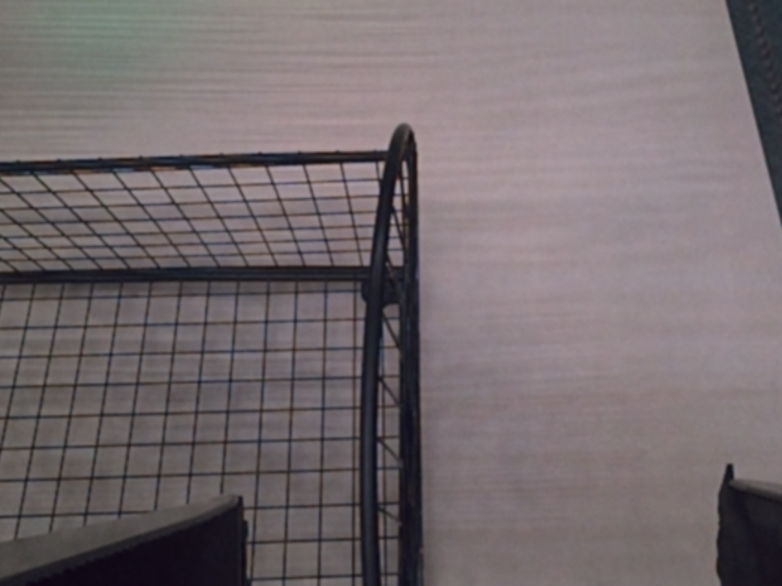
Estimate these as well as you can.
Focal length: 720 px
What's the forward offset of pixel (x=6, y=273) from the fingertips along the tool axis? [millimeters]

Approx. 239mm

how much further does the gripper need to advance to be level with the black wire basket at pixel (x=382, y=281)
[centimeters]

Approx. 7.1cm

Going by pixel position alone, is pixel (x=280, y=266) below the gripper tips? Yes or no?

No

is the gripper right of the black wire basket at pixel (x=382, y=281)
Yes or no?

Yes

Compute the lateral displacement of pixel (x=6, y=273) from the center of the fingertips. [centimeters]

Left: 20.4cm

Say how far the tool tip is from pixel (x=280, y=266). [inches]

Approx. 10.1in

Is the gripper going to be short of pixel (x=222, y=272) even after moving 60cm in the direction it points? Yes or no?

No

